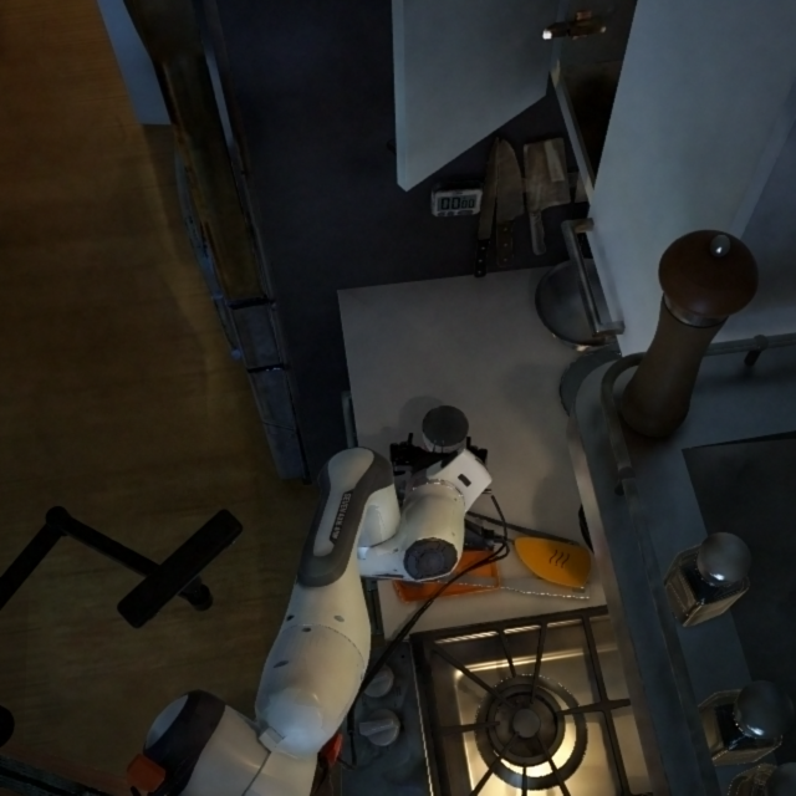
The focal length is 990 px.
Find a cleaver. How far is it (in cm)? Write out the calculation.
Pixel: (550, 185)
Edge pixels: (526, 198), (569, 193)
Size in pixels = sqrt((569 - 526)^2 + (198 - 193)^2) = 43 px
Actual size ≈ 7.4 cm
Distance = focal length * actual size / size in pixels = 990 * 7.4 / 43 = 170.4 cm
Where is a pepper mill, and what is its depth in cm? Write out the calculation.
Pixel: (663, 366)
Edge pixels: (643, 358), (696, 379)
Size in pixels = sqrt((696 - 643)^2 + (379 - 358)^2) = 57 px
Actual size ≈ 4.2 cm
Distance = focal length * actual size / size in pixels = 990 * 4.2 / 57 = 72.9 cm
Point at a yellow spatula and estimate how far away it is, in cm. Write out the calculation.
Pixel: (549, 557)
Edge pixels: (517, 552), (589, 570)
Size in pixels = sqrt((589 - 517)^2 + (570 - 552)^2) = 74 px
Actual size ≈ 11.5 cm
Distance = focal length * actual size / size in pixels = 990 * 11.5 / 74 = 153.9 cm
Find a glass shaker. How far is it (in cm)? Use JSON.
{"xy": [710, 582], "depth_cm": 66.5}
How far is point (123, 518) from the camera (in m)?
2.618
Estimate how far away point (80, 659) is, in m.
2.440
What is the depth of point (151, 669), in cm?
242.5
